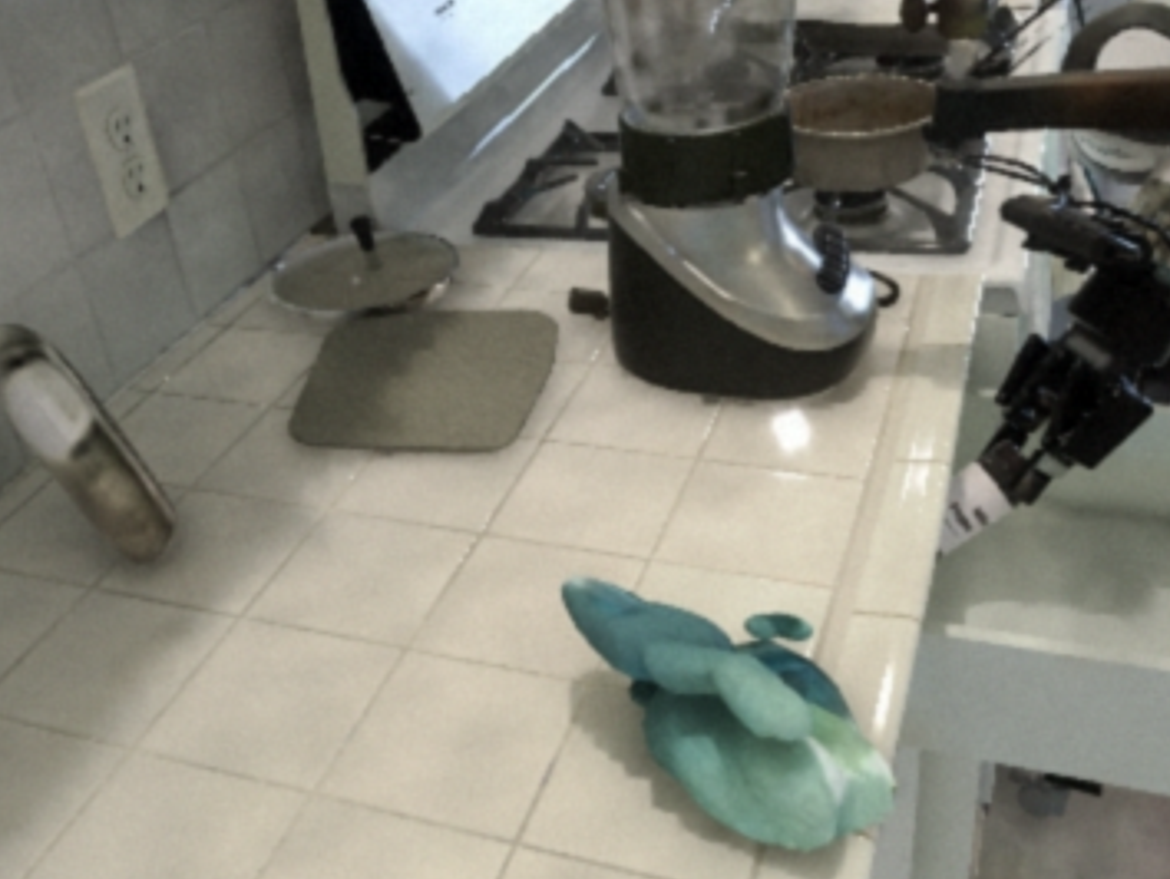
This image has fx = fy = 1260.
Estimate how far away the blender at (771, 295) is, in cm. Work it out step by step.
Physical size ≈ 19.0 cm
Edge pixels: (608, 283), (878, 304)
Size in pixels = sqrt((878 - 608)^2 + (304 - 283)^2) = 271 px
Distance from the camera = focal length * physical size / size in pixels = 1260 * 19.0 / 271 = 88.3 cm
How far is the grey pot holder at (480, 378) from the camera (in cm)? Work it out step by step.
Physical size ≈ 18.8 cm
Edge pixels: (307, 380), (548, 380)
Size in pixels = 548 - 307 = 241 px
Distance from the camera = focal length * physical size / size in pixels = 1260 * 18.8 / 241 = 98.3 cm
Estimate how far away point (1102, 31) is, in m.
0.836
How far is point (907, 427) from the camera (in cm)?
84.7
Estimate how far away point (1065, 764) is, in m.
0.818
